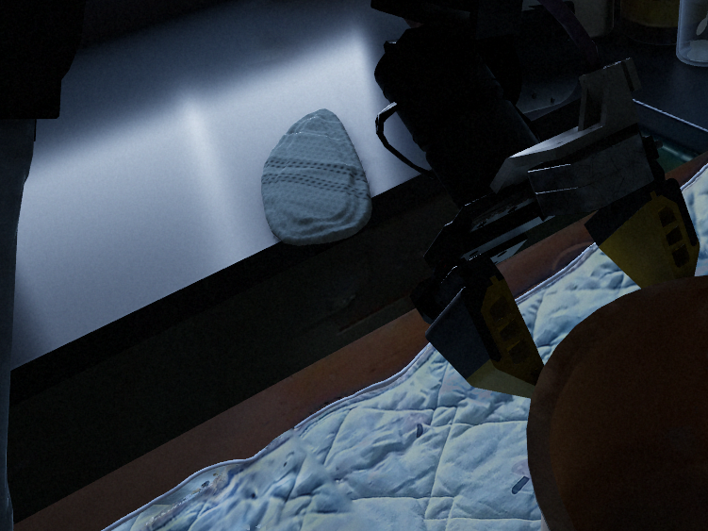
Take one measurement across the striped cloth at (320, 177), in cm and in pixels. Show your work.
True span ≈ 11.5 cm
Endpoints: (262, 200), (361, 162)
Span in the image = √((361 - 262)² + (200 - 162)²) = 106 px
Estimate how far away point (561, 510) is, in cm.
34.5
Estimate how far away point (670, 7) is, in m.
1.058
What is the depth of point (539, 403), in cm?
39.0
